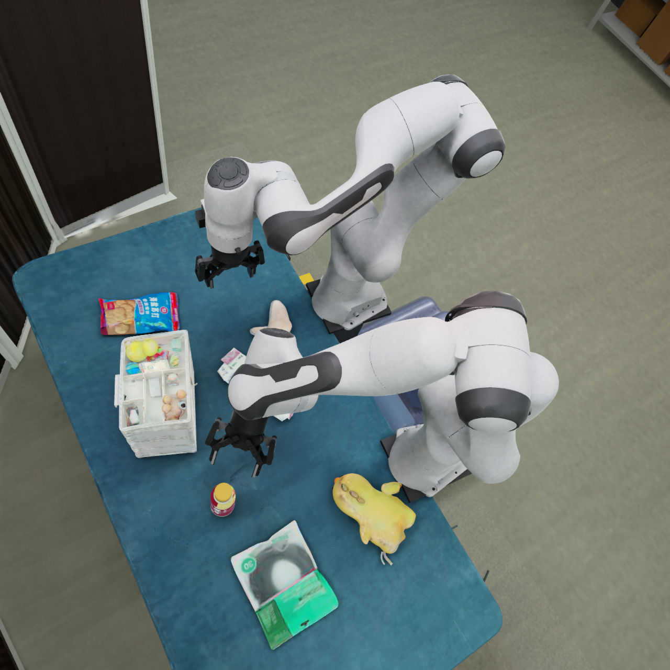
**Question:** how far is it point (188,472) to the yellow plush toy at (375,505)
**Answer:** roughly 1.5 feet

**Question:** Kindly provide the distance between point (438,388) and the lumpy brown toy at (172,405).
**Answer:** roughly 1.8 feet

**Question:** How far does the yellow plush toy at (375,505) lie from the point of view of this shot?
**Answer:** roughly 4.1 feet

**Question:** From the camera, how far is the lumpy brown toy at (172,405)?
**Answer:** roughly 3.6 feet

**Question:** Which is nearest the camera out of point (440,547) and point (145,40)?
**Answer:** point (440,547)

